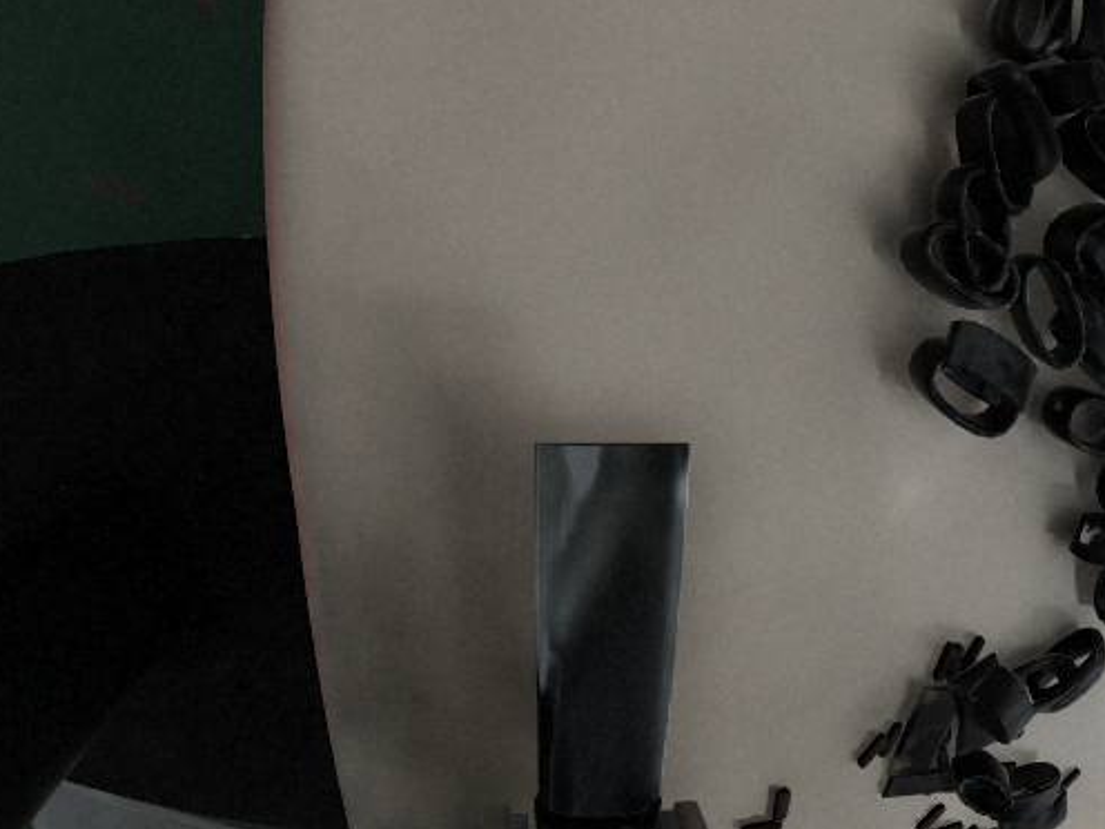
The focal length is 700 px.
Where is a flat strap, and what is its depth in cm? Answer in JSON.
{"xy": [580, 551], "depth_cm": 9.7}
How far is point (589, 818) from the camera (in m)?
0.10
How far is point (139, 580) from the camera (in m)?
0.47
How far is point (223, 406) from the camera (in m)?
0.49
